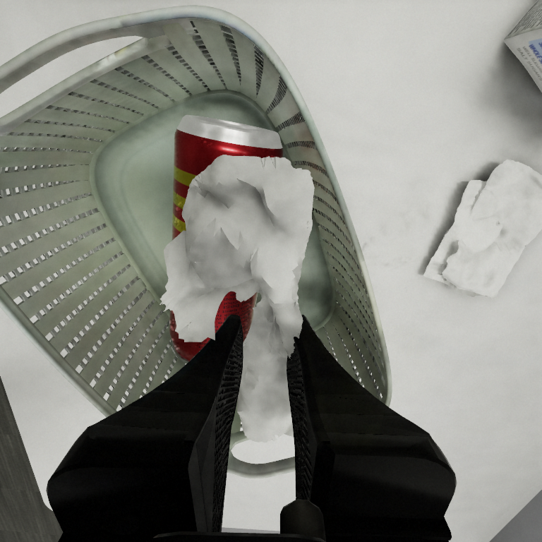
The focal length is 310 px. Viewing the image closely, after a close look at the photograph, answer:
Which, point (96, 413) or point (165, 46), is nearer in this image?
point (165, 46)

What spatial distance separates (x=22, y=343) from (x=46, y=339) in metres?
0.163

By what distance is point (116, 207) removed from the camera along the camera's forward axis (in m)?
0.208

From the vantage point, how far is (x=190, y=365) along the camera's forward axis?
3.29 inches

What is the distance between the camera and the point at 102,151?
186 millimetres

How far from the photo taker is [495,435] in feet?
1.050

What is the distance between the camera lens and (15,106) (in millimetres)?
183

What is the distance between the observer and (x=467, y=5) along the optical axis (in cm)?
16.0

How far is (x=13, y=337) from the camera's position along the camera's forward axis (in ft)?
0.866

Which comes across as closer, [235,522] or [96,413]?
[96,413]

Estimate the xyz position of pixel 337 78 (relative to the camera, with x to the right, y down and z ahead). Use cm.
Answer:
(3.8, -11.1, 17.6)

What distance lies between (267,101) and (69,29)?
9.3cm

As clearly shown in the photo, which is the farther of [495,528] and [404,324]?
[495,528]

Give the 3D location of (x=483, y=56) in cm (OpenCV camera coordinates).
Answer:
(11.8, -12.0, 17.0)

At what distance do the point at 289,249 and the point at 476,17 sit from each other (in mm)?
184

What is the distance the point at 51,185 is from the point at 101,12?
0.096m

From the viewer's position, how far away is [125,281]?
0.210 metres
